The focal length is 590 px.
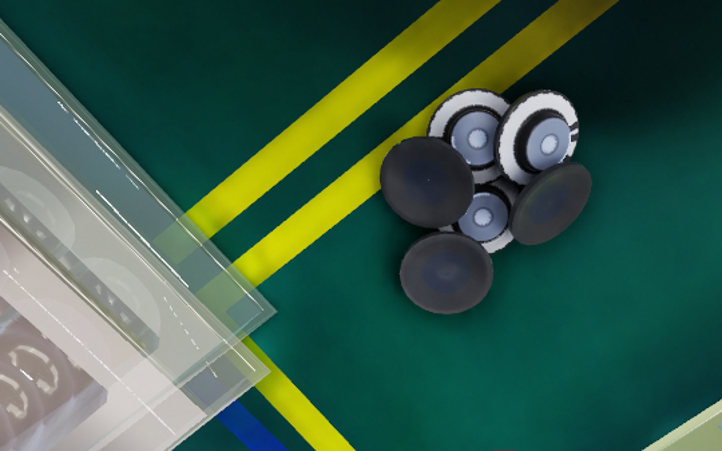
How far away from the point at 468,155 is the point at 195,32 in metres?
0.122

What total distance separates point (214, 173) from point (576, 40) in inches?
6.38

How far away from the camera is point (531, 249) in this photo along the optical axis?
0.270 metres

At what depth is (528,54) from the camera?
0.245m

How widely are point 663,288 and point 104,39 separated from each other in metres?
0.269

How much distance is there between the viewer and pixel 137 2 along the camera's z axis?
23.9 cm

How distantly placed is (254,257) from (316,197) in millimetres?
40

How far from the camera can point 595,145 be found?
256mm

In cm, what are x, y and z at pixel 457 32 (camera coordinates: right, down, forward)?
(4.0, -7.9, 24.2)

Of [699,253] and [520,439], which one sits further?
[520,439]

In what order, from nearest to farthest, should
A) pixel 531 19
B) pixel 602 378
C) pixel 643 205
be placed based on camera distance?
pixel 531 19
pixel 643 205
pixel 602 378

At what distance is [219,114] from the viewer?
25.2 centimetres

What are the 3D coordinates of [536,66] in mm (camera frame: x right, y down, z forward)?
(73, -66, 246)

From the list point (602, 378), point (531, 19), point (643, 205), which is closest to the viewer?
point (531, 19)

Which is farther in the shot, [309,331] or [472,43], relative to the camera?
[309,331]

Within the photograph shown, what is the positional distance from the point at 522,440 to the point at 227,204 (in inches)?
7.36

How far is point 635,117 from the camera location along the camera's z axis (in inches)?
9.94

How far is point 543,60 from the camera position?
0.246 metres

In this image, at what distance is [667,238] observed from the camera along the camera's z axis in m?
0.268

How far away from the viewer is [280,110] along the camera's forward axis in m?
0.252

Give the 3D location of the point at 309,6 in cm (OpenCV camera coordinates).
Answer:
(-2.1, -8.8, 24.0)

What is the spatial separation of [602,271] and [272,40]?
0.586 feet

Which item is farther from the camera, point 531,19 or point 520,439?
point 520,439
